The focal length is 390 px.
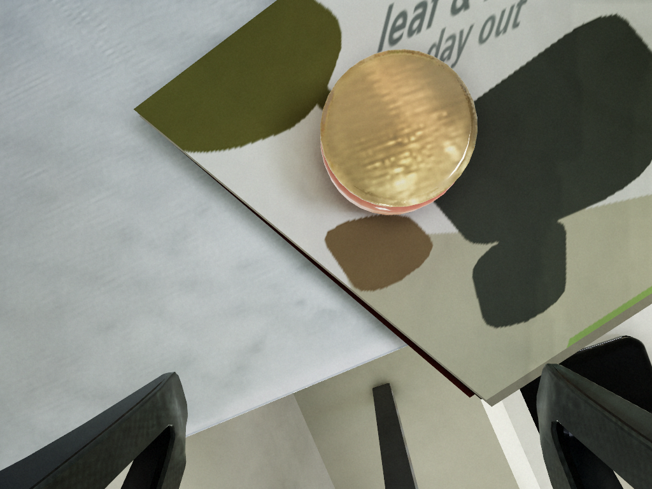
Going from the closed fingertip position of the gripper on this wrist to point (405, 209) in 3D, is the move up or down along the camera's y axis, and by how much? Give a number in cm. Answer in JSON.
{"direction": "up", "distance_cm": 4.9}

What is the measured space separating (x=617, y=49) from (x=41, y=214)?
0.291 metres

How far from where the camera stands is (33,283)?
21.6 cm

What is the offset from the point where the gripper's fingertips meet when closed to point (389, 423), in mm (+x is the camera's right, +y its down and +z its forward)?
(112, 296, 636)

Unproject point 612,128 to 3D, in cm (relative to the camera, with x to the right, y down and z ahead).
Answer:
(12.2, -4.9, 16.8)

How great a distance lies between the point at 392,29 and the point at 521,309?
0.135m

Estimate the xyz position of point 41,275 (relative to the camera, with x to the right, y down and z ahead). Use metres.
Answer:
(-0.156, 0.017, 0.216)

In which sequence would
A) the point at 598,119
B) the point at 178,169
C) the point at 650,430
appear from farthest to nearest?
the point at 178,169 > the point at 598,119 > the point at 650,430

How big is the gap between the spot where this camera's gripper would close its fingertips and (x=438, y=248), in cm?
9.7

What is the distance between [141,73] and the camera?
209 millimetres

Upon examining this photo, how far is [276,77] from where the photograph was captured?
17.7 centimetres

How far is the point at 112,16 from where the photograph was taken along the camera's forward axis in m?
0.209

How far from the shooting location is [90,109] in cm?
21.1

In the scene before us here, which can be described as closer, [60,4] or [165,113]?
[165,113]

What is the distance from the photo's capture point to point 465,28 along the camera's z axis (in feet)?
0.560

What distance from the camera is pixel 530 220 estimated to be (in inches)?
6.76

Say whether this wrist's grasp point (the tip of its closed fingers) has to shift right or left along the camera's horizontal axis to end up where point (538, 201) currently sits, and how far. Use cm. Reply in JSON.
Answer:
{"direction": "right", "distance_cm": 8.5}

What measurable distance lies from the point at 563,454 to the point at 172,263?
187 millimetres

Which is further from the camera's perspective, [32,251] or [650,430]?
[32,251]

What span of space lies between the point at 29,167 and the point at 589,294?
0.286 meters

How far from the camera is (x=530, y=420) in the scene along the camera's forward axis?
26.0 cm

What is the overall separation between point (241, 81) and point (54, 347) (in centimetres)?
17.6

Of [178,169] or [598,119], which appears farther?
[178,169]

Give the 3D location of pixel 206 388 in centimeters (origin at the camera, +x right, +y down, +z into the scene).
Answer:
(-6.4, 7.7, 21.2)

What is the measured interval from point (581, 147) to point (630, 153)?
2.1 cm

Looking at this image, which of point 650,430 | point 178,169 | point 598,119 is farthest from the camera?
point 178,169

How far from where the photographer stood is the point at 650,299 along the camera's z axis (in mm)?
170
